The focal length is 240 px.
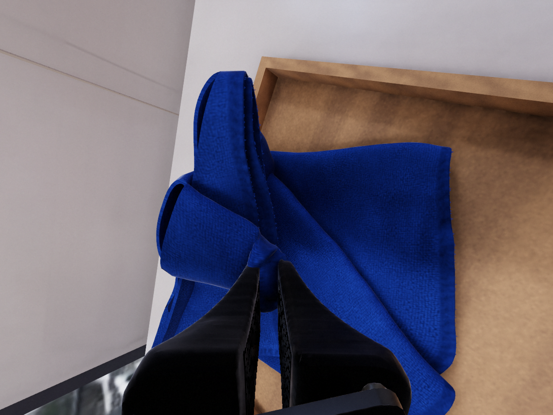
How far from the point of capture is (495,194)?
0.407 ft

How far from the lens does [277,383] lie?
20.2 centimetres

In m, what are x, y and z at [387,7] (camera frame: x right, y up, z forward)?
(0.075, 0.136, 0.162)

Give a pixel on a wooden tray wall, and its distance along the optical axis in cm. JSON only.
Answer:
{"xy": [310, 71], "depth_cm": 16.8}

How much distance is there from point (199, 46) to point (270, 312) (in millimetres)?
297

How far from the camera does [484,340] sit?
0.126m

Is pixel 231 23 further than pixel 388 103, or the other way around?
pixel 231 23

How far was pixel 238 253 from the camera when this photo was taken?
0.111 meters

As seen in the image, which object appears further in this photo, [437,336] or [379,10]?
[379,10]

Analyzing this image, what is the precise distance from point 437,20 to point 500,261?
14.4cm

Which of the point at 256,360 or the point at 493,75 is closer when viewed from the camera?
the point at 256,360

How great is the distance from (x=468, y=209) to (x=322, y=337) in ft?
0.405

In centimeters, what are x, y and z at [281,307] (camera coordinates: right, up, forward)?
(0.2, -3.6, 8.6)

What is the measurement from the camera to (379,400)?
0.034 metres

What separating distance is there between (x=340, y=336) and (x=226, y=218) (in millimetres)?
73

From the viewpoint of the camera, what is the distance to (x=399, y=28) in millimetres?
158

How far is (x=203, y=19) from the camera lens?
276mm

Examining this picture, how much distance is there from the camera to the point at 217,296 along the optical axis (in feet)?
0.481
